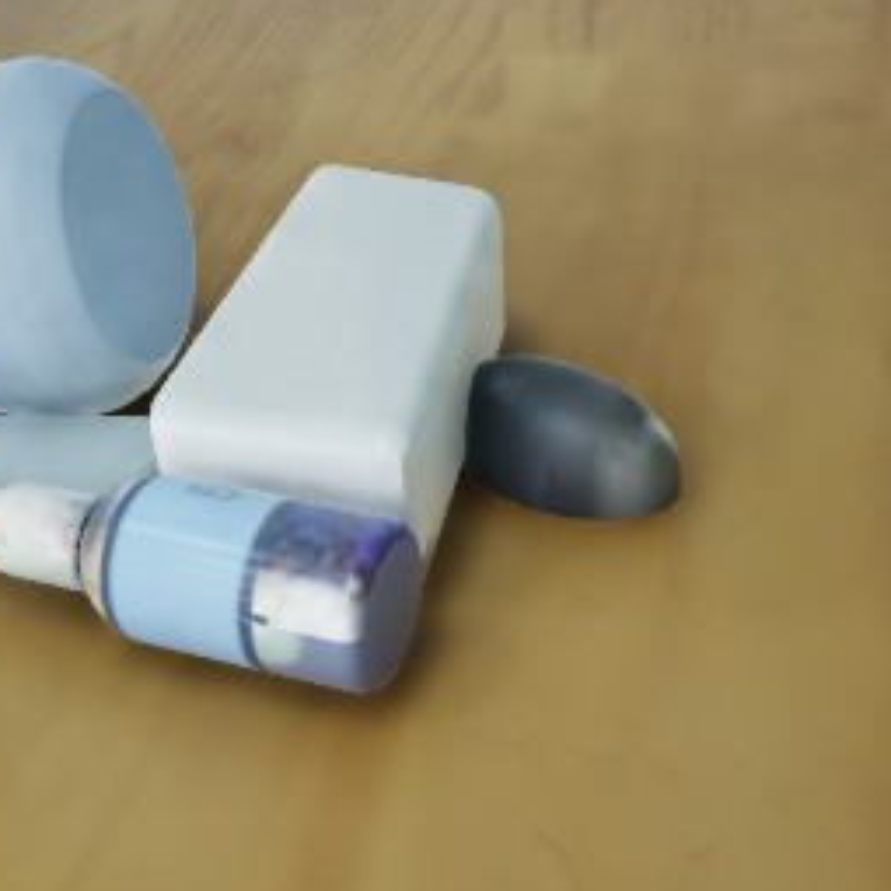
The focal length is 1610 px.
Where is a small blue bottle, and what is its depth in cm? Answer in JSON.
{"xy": [302, 613], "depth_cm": 33.1}
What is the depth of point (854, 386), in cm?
43.3
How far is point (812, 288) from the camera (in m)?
0.475
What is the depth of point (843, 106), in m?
0.573
